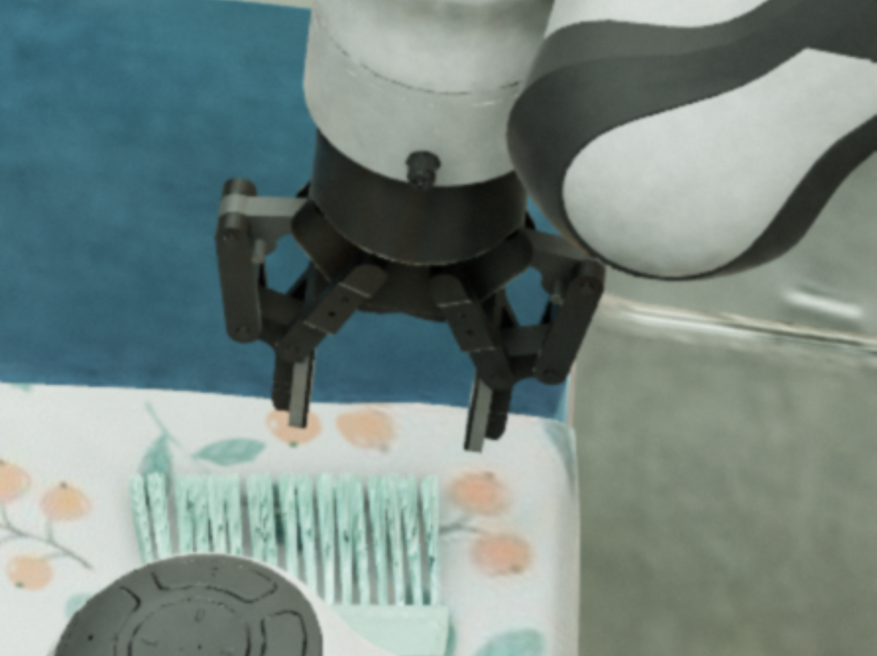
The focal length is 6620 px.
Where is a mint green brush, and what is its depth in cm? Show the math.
Position in the image: (366, 621)
Edge pixels: (322, 569), (438, 560)
Size in the image = sqrt((438 - 322)**2 + (569 - 560)**2) = 116 px
True size ~ 4.5 cm
Distance = focal length * true size / size in the image = 6620 * 4.5 / 116 = 256.8 cm
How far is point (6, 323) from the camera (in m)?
2.613
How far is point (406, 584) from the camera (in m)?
2.530
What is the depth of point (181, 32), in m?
2.713
